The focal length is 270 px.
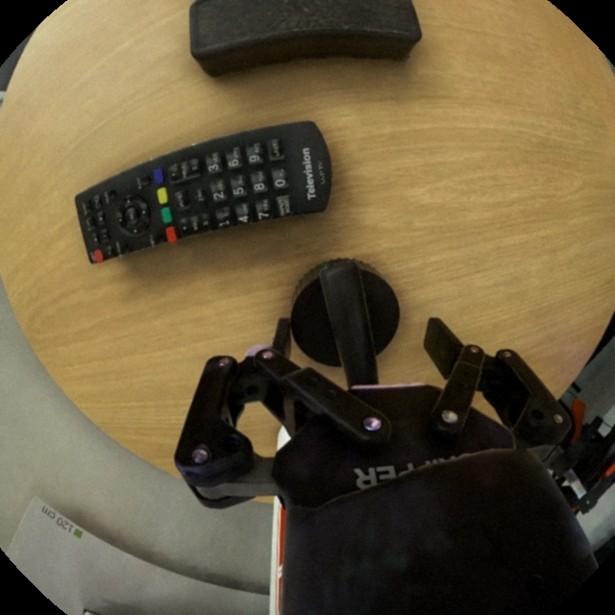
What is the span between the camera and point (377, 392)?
0.094 meters

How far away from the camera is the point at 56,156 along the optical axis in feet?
0.390

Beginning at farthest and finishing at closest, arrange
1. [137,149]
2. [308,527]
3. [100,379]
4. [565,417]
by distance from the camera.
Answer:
[100,379] → [137,149] → [565,417] → [308,527]

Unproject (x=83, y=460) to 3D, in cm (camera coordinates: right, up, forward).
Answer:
(-26.8, -18.3, 20.4)

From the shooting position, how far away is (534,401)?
0.244ft

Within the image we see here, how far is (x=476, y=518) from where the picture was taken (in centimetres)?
2.6

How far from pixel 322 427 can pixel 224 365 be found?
49mm

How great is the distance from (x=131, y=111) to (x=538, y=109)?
0.298 metres

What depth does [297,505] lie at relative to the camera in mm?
54

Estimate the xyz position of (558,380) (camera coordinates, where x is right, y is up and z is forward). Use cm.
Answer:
(32.4, -9.4, 23.0)

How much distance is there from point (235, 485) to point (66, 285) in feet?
0.726

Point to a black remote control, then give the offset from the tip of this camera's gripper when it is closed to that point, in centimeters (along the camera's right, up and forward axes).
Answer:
[128, 197], offset (-13.3, 7.1, -5.3)

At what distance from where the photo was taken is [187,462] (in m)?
0.061

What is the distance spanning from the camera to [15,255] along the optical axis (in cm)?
14.7

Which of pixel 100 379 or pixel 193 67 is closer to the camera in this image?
pixel 193 67

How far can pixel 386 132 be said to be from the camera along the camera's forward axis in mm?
132

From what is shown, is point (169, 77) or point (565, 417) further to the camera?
point (169, 77)

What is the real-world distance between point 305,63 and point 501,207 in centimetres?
16.2
